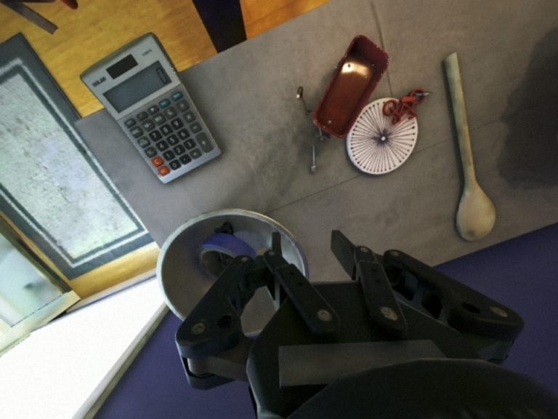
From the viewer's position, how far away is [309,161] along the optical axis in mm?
256

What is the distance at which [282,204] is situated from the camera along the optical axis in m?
0.272

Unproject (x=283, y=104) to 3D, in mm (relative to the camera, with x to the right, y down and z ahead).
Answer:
(7, -148, 233)

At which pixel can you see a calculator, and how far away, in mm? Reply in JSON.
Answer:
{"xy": [163, 105], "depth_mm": 211}

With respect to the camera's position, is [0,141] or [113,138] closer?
[113,138]

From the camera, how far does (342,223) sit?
287mm

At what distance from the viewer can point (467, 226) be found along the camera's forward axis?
295 mm

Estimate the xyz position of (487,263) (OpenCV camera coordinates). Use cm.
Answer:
(37.8, 9.8, 30.0)

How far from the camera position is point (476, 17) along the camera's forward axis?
216 millimetres

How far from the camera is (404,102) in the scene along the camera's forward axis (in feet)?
0.752

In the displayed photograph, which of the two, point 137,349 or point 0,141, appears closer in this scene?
point 137,349

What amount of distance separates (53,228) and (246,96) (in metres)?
1.579

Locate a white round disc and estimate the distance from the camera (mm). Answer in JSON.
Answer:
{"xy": [381, 156], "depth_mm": 251}

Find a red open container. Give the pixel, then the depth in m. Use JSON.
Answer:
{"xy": [347, 94], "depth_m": 0.210}

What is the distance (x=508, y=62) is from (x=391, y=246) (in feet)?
1.003

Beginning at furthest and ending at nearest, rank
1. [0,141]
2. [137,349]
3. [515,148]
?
[0,141]
[137,349]
[515,148]

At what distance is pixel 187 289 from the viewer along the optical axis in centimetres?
25.2

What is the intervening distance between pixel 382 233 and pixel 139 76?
0.418 m

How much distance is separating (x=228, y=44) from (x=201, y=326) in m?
0.685

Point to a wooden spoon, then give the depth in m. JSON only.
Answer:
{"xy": [477, 218], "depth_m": 0.291}

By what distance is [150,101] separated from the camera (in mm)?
211
